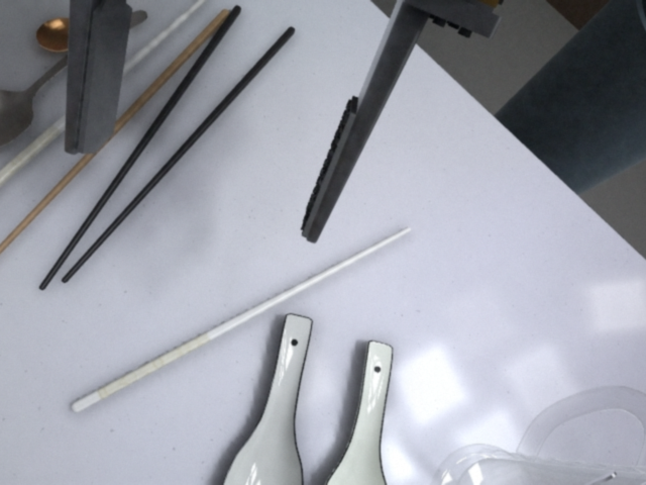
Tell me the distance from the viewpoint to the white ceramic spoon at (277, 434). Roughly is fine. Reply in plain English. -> As far as I can tell, the white ceramic spoon at (277, 434) is 27 cm from the camera.
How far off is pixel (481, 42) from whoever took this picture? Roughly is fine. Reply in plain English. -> The distance between the lens and pixel (481, 42) is 152 cm.
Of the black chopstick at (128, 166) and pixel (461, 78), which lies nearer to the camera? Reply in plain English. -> Of the black chopstick at (128, 166) and pixel (461, 78), the lower depth value goes to the black chopstick at (128, 166).
